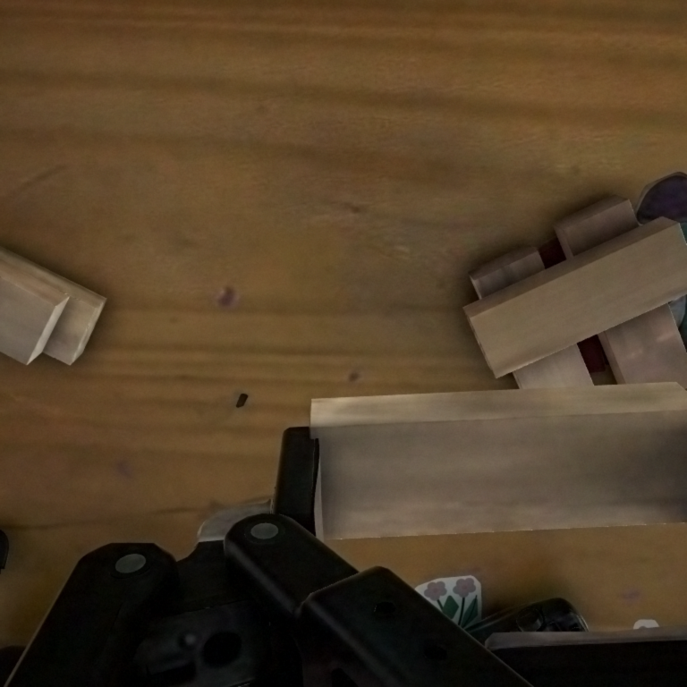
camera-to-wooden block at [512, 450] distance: 15.2 cm
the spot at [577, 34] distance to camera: 27.3 cm
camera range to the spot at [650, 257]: 26.6 cm
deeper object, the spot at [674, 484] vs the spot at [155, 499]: the spot at [155, 499]
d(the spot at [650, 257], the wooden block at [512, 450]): 14.2 cm
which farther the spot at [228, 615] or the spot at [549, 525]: the spot at [549, 525]
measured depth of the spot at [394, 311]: 30.1 cm
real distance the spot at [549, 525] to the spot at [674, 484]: 2.5 cm
